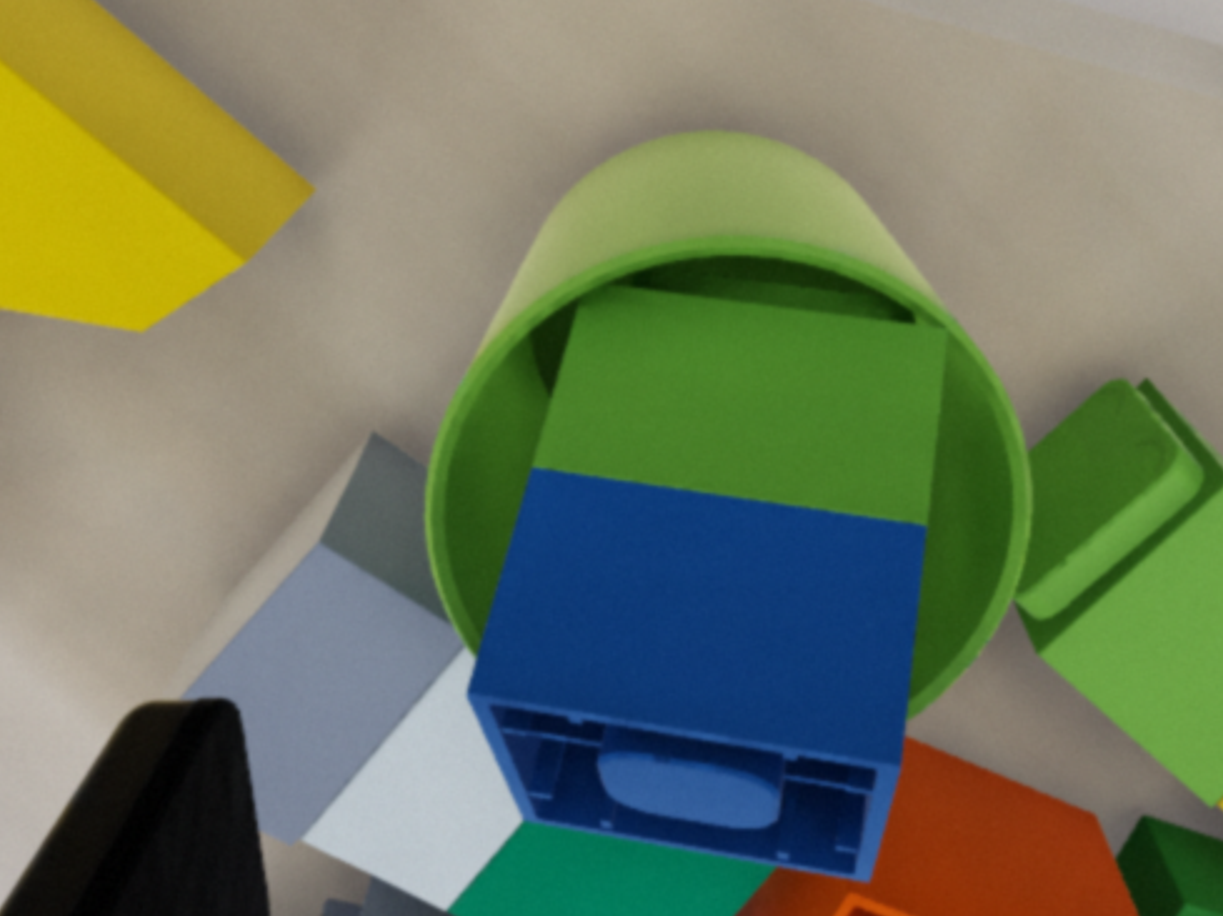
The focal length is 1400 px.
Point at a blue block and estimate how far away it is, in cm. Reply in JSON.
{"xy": [756, 679], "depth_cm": 10.2}
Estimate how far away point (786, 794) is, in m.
0.126
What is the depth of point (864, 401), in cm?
11.5
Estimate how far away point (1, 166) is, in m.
0.140
